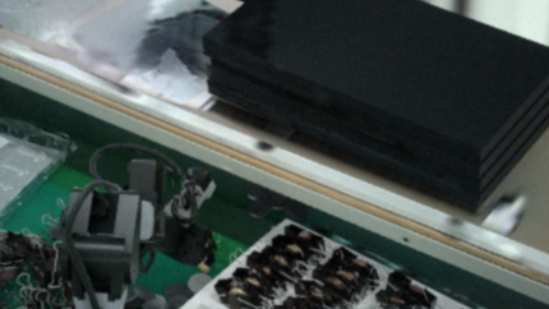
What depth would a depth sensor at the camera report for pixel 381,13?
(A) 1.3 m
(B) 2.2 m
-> B
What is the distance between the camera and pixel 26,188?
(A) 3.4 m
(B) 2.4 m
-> B
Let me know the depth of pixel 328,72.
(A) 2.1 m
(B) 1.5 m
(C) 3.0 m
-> A
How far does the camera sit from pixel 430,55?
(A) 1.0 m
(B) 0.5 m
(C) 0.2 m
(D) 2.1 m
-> D
